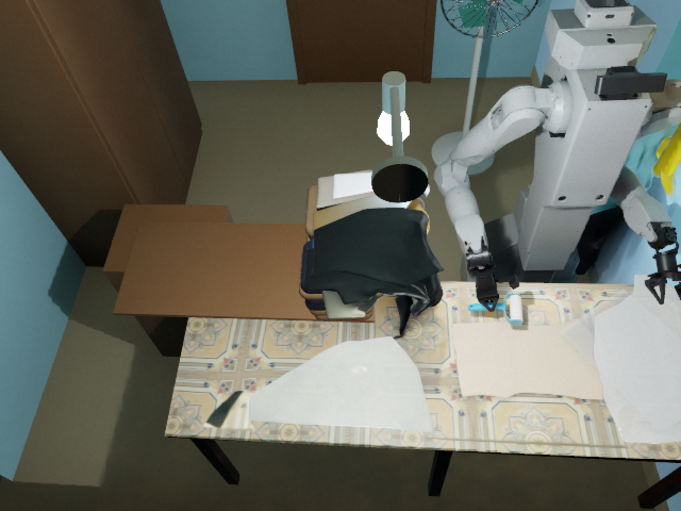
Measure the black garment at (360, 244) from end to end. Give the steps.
Real span ~ 36.6 cm
Opposite edges: (313, 242), (430, 248)
Apparent span = sqrt((430 - 313)**2 + (248 - 242)**2) = 117 px
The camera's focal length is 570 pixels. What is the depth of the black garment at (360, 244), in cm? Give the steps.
Distance = focal length * real span / apparent span = 570 * 36.6 / 117 = 178.3 cm
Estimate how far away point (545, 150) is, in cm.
192.0
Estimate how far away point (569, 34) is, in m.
1.607
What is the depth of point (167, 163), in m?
3.051
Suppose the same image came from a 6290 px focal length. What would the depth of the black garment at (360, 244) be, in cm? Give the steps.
Distance = focal length * real span / apparent span = 6290 * 36.6 / 117 = 1967.6 cm
